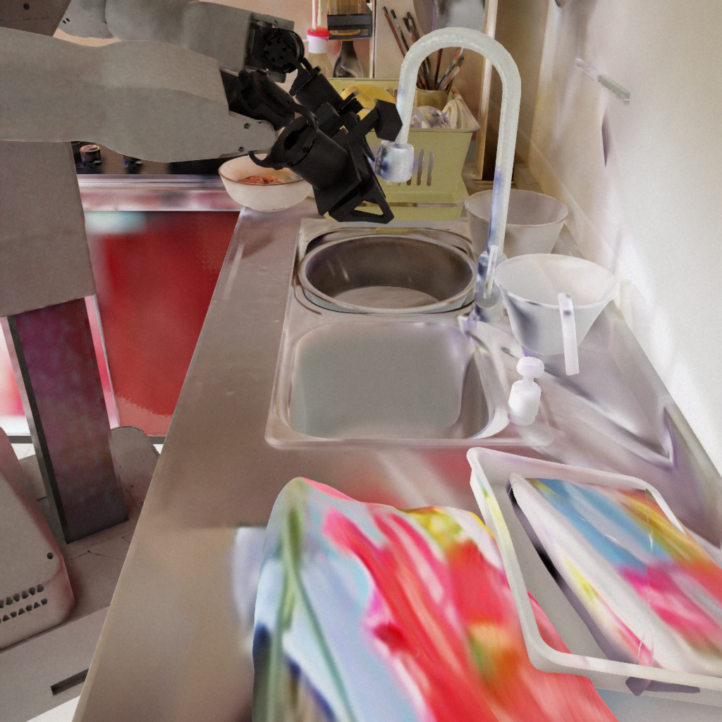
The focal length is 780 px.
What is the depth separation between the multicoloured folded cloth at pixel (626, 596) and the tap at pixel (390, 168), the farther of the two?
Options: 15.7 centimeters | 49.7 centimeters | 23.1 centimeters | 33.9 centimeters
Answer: 49.7 centimeters
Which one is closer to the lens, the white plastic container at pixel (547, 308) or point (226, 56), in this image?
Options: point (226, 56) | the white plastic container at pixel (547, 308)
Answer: the white plastic container at pixel (547, 308)
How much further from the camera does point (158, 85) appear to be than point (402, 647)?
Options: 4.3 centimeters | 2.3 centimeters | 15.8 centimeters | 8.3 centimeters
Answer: 15.8 centimeters
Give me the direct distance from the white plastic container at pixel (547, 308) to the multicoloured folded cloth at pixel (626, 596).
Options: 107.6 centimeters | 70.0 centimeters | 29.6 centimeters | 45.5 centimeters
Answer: 45.5 centimeters
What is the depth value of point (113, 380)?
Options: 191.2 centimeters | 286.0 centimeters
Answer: 191.2 centimeters
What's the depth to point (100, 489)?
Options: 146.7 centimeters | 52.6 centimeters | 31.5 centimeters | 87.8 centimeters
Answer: 146.7 centimeters
